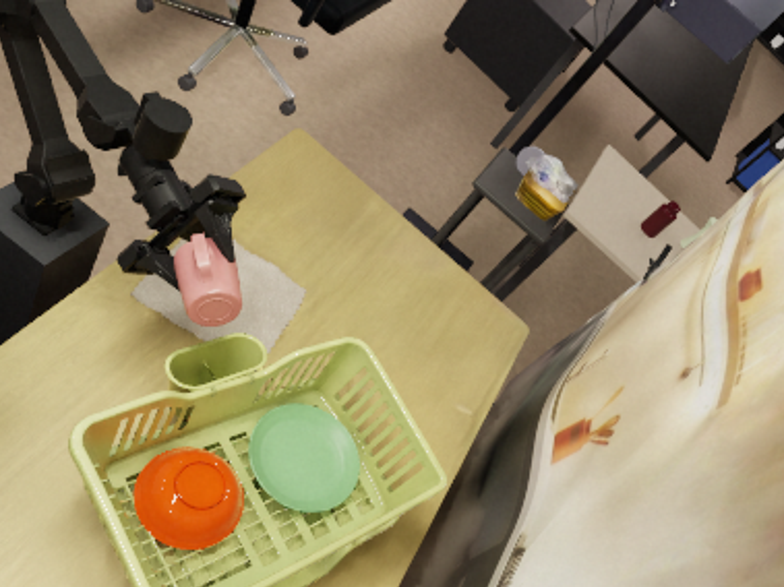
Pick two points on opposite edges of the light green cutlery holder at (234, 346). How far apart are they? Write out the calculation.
Real size: about 14.6 cm
Edges: (169, 380), (266, 351)
Size in the image = sqrt((266 - 169)^2 + (380 - 351)^2) = 101 px
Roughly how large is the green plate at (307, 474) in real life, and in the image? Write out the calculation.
Real size: about 17.8 cm
Edges: (262, 416), (345, 498)
Size in the image = sqrt((345 - 262)^2 + (498 - 416)^2) = 117 px
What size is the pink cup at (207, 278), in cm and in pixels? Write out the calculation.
Real size: about 11.9 cm
Edges: (199, 233), (217, 326)
Size in the image = sqrt((217 - 199)^2 + (326 - 233)^2) = 95 px
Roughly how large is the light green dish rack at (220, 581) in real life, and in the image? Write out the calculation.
Real size: about 45.7 cm
Edges: (111, 543), (405, 404)
Size in the image = sqrt((405 - 111)^2 + (543 - 404)^2) = 325 px
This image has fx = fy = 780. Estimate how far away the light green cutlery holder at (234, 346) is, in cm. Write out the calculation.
Depth = focal length * real size / size in the image = 780 * 14.6 / 101 = 112.8 cm
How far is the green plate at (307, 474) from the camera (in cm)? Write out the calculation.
Depth = focal length * real size / size in the image = 780 * 17.8 / 117 = 118.7 cm
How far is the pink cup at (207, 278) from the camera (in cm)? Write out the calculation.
Depth = focal length * real size / size in the image = 780 * 11.9 / 95 = 97.7 cm
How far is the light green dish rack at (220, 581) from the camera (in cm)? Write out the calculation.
Depth = focal length * real size / size in the image = 780 * 45.7 / 325 = 109.7 cm
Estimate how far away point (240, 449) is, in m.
1.179
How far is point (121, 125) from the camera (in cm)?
99.0
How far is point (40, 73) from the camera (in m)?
1.098
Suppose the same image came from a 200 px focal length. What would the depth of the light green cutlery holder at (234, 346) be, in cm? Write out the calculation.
Depth = focal length * real size / size in the image = 200 * 14.6 / 101 = 28.9 cm
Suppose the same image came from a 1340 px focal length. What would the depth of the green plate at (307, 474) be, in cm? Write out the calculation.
Depth = focal length * real size / size in the image = 1340 * 17.8 / 117 = 203.9 cm
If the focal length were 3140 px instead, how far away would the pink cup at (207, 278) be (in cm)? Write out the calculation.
Depth = focal length * real size / size in the image = 3140 * 11.9 / 95 = 393.3 cm
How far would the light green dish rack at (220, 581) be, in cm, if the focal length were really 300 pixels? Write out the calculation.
Depth = focal length * real size / size in the image = 300 * 45.7 / 325 = 42.2 cm
